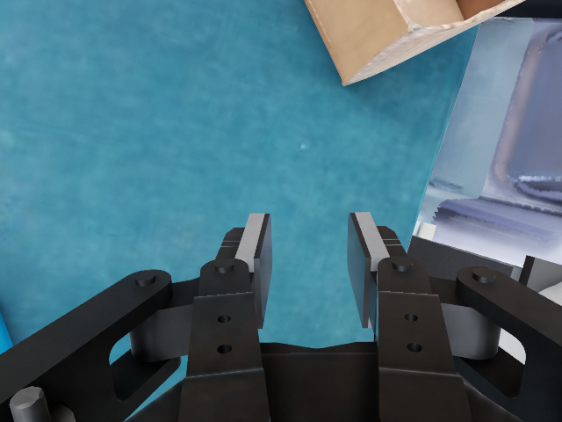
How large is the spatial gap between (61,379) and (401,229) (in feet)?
1.266

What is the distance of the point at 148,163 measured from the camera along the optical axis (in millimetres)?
409

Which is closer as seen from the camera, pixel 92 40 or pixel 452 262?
pixel 92 40

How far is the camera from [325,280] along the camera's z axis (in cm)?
43.5

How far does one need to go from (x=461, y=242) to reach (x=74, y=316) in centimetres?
81.3

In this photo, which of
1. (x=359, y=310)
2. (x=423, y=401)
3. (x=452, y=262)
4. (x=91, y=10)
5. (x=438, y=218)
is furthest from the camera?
(x=438, y=218)

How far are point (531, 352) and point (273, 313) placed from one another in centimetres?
35.1

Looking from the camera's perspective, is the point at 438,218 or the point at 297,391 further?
the point at 438,218

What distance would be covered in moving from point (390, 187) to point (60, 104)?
11.68 inches

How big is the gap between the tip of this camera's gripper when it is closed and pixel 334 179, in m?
0.279

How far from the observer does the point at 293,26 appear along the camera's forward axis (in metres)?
0.415

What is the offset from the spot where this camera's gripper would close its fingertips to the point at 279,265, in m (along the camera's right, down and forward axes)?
(-0.011, 0.037, 0.273)

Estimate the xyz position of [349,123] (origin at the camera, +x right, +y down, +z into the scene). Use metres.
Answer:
(0.063, -0.080, 0.427)

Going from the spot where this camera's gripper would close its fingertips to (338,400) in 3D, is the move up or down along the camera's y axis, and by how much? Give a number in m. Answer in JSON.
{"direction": "down", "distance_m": 0.019}

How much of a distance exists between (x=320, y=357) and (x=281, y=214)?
0.341m

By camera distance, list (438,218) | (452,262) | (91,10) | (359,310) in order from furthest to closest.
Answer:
1. (438,218)
2. (452,262)
3. (91,10)
4. (359,310)

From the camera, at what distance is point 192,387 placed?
0.223ft

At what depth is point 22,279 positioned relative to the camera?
40.4 centimetres

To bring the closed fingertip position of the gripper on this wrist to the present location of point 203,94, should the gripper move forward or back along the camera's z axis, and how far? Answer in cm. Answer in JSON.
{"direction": "forward", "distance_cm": 25.4}

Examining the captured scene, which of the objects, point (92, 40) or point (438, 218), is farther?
point (438, 218)

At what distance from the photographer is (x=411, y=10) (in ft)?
1.374

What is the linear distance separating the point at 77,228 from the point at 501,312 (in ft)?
1.244

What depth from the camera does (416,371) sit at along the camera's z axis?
72 millimetres

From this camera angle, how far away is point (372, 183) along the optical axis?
17.07 inches

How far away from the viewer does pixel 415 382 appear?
6.7cm

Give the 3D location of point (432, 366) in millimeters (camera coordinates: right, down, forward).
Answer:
(24, 25, 74)

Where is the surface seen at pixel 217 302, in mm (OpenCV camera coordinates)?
(-13, 18, 94)
